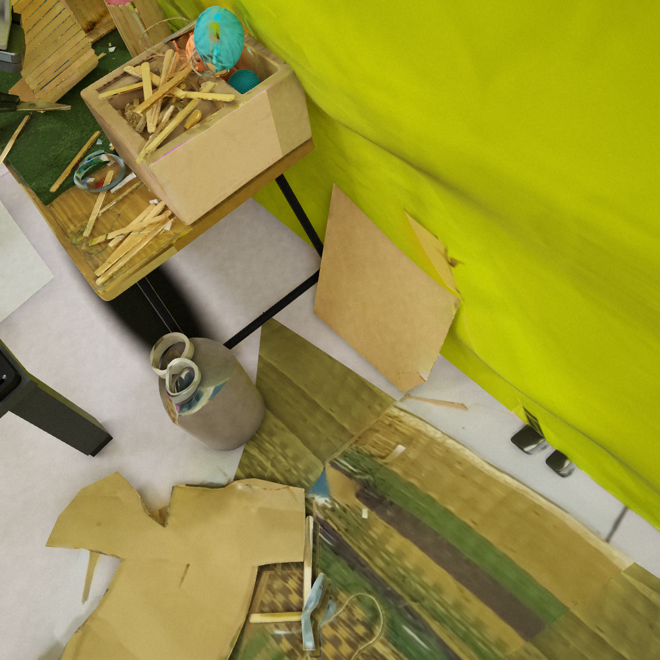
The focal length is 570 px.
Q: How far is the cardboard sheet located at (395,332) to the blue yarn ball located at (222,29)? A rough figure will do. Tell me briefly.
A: Roughly 41 centimetres in a straight line.
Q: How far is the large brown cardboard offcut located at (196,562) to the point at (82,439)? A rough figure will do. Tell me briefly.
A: Roughly 24 centimetres in a straight line.
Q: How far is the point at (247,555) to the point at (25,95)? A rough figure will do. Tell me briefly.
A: Roughly 74 centimetres in a straight line.
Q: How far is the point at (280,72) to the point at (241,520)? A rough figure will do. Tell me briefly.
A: Roughly 54 centimetres in a straight line.
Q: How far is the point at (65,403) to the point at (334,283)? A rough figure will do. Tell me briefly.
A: Roughly 40 centimetres in a straight line.
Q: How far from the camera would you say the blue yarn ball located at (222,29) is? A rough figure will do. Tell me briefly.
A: Maybe 61 centimetres.
